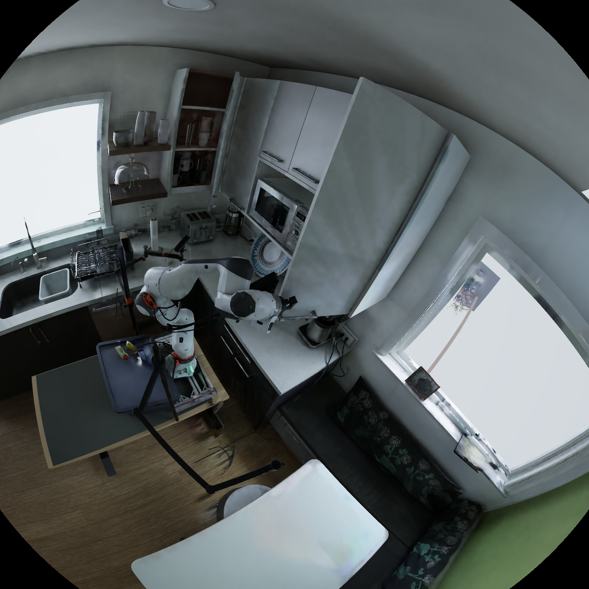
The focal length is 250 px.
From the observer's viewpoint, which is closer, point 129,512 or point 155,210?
point 129,512

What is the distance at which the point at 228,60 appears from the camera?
4.168ft

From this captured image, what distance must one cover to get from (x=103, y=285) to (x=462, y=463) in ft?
9.172

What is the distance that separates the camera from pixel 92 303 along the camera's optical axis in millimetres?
1323

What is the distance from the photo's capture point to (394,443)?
1.408 m

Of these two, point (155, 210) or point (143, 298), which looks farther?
point (155, 210)

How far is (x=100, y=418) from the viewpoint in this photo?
0.974m

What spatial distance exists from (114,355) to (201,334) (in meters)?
1.128

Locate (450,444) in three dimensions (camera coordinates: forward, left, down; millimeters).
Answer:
(1241, -1043, 1000)

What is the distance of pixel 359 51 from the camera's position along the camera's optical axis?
59.8 cm

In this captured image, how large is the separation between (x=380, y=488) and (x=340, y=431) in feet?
1.791

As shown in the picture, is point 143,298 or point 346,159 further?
point 143,298

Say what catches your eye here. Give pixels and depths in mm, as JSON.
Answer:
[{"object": "dish drying rack", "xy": [109, 257], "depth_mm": 1543}, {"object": "cabinet door", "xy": [288, 120], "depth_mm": 1105}, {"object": "steel coffee carafe", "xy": [313, 332], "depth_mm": 1580}, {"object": "floral cushion", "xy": [384, 430], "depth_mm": 1466}]

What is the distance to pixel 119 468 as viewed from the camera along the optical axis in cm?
128.3

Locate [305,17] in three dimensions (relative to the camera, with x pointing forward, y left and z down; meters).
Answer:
(0.414, -0.033, -0.821)

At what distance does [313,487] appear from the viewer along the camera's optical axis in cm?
110.8

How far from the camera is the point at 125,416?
1.051 meters

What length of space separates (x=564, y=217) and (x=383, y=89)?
3.053 ft
